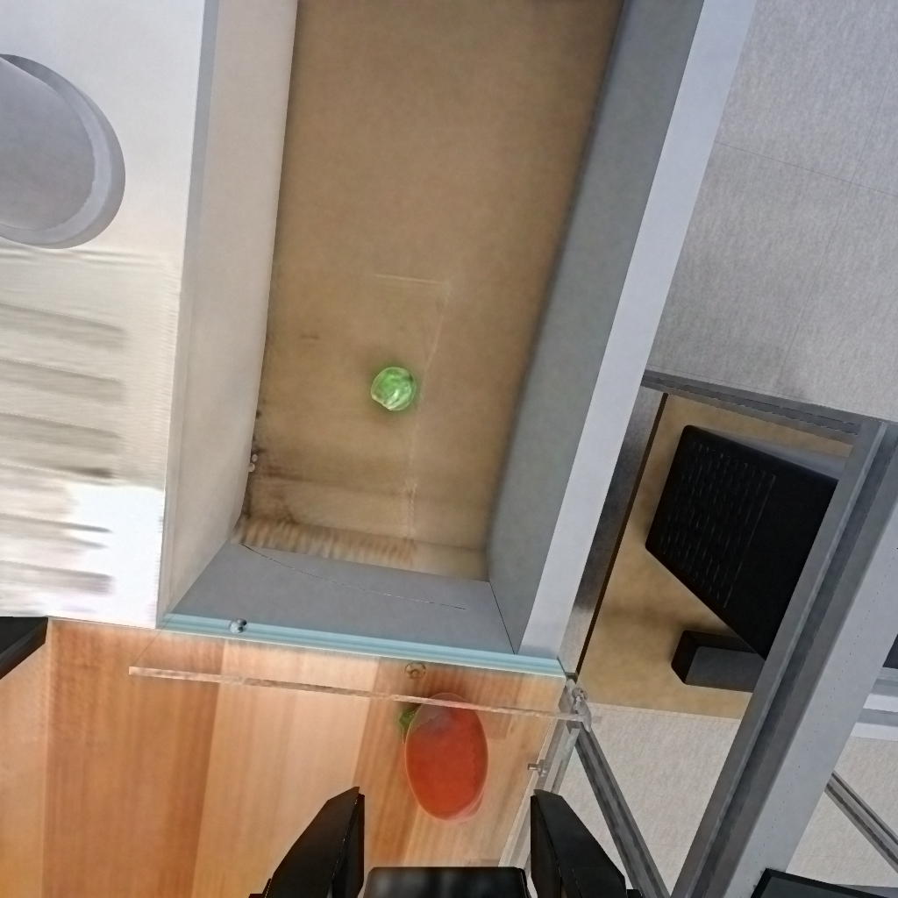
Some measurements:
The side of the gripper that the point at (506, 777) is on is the right.
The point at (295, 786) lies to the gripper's left.
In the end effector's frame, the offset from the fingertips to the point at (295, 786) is 0.066 m to the left, 0.028 m down and 0.065 m forward.
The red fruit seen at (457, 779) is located 0.021 m from the end effector's fingertips.
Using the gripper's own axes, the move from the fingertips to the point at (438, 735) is 0.003 m to the left, 0.012 m up and 0.029 m forward.
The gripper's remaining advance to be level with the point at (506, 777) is 0.075 m.
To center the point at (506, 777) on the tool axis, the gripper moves 0.027 m to the right and 0.030 m down.
